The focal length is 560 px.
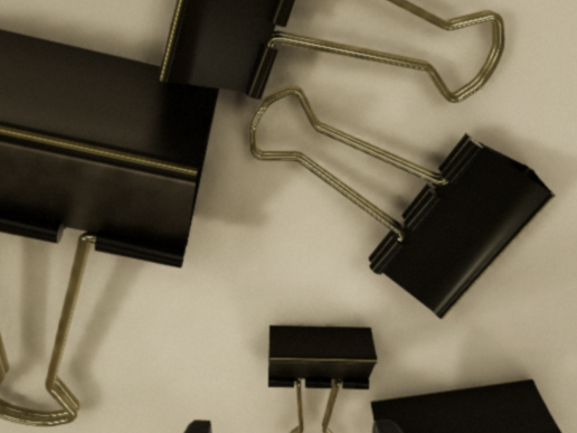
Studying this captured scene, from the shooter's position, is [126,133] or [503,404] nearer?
[126,133]

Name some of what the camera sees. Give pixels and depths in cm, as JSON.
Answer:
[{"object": "small black clip", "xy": [328, 357], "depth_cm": 10.0}, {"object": "extra large black clip", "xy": [135, 182], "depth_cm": 6.7}]

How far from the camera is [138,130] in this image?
6.7 centimetres

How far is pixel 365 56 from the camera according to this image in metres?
0.077

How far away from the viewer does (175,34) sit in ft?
0.222

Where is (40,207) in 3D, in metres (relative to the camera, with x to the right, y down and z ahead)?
(-0.035, -0.001, 0.078)

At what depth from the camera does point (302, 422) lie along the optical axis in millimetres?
115

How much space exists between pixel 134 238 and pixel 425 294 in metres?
0.047

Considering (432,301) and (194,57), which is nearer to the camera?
(194,57)

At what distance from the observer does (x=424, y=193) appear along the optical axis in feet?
0.292

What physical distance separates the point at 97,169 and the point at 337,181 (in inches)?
1.51

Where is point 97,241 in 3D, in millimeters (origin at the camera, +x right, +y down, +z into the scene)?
(-28, 4, 81)

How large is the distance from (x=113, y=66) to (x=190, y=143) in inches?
0.80

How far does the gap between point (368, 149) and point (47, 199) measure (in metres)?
0.046

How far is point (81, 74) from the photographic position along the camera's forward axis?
7.4cm

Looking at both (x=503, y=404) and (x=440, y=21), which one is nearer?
(x=440, y=21)

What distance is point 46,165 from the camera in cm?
6.6

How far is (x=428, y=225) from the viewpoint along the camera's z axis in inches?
3.53
